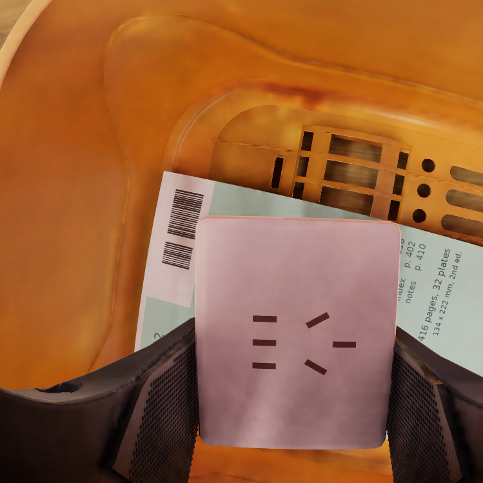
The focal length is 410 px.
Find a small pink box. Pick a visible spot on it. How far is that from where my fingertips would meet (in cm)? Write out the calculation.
Where the fingertips would meet: pixel (294, 320), depth ≈ 14.3 cm
Small pink box: pixel (266, 300), depth ≈ 11.6 cm
Ahead = object depth - fingertip depth = 11.6 - 14.3 = -2.7 cm
Right of the fingertips ≈ -0.8 cm
Down from the fingertips ≈ -0.9 cm
Distance = √(ahead² + right² + down²) = √((-2.7)² + (-0.8)² + (-0.9)²) = 3.0 cm
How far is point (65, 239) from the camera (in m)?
0.172
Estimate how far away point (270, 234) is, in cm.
11.5
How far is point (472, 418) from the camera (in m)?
0.073
